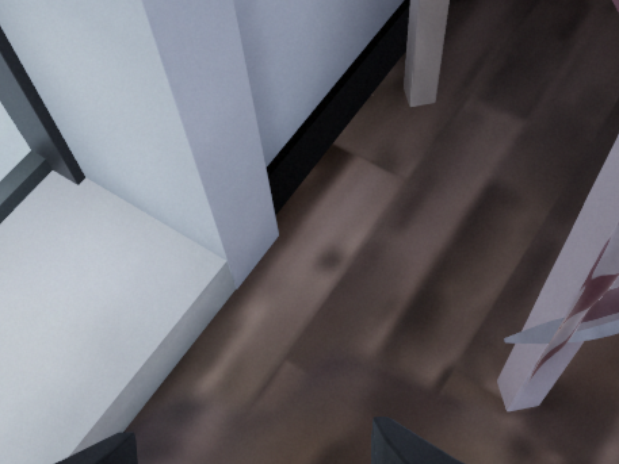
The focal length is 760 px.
Which is further off, the point at (193, 333) or the red-white checkered tablecloth near (603, 288)? the point at (193, 333)
What's the distance from my viewpoint to the point at (226, 149) in centimetres? 86.2 cm
The point at (110, 418) vs the point at (304, 169): is the first one nearer the camera? Return a boolean. true
closest to cam between the point at (434, 225) and the point at (122, 420)? the point at (122, 420)
If I'm looking through this camera, how far away is the point at (164, 395) in centimetres? 101.3 cm
